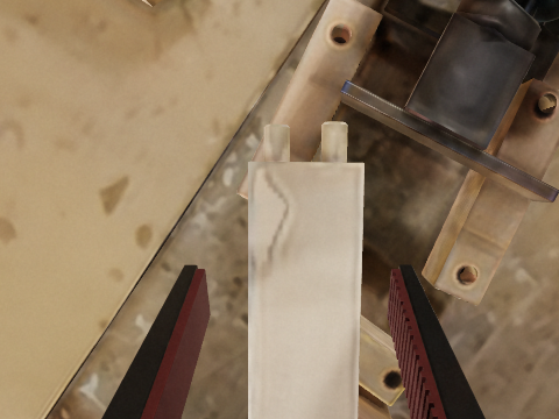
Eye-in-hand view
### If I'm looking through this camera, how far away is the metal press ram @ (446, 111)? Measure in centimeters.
19.1 centimeters

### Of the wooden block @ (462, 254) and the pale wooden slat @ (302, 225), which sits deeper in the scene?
The wooden block

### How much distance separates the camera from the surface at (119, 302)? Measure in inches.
10.6 inches

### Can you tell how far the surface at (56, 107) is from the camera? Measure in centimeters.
26.2 centimeters

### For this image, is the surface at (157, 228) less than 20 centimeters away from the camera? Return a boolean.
False

